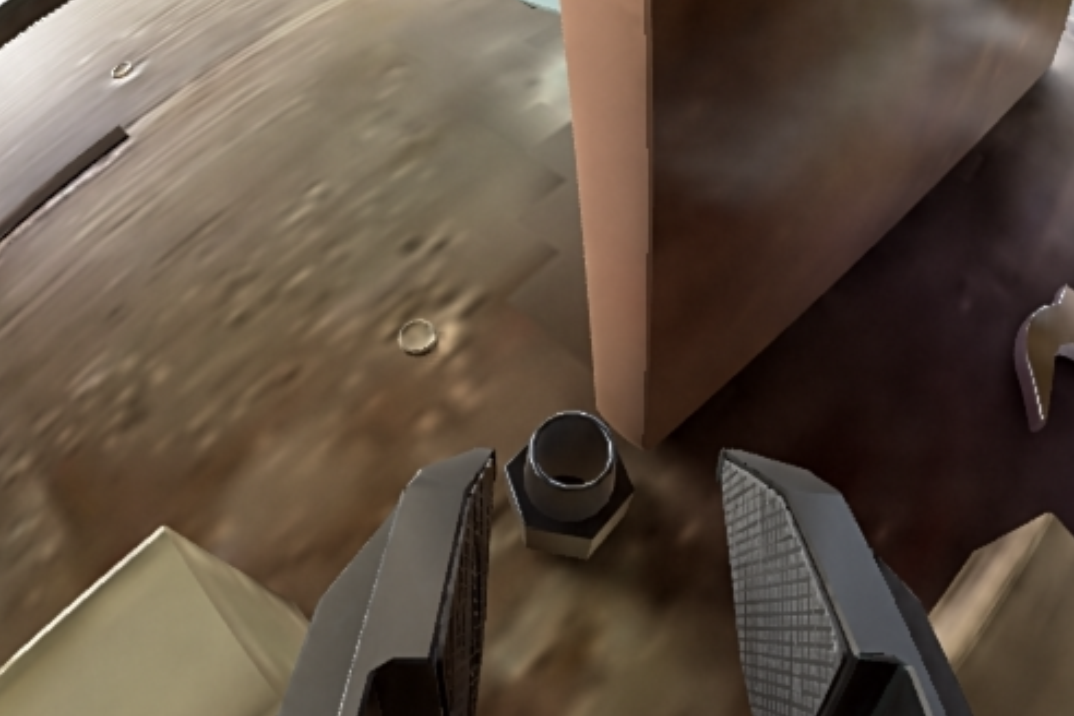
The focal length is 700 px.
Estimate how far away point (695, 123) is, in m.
0.08
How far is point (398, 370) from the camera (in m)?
0.16
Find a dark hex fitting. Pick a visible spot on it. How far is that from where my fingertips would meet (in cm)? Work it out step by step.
Where the fingertips would meet: pixel (620, 439), depth ~ 10.5 cm
Dark hex fitting: pixel (605, 496), depth ~ 12.3 cm
Ahead = object depth - fingertip depth = 12.3 - 10.5 = 1.8 cm
Right of the fingertips ~ 0.0 cm
Down from the fingertips ~ 1.1 cm
Distance = sqrt(ahead**2 + right**2 + down**2) = sqrt(1.8**2 + 0.0**2 + 1.1**2) = 2.1 cm
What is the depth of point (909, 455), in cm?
14.7
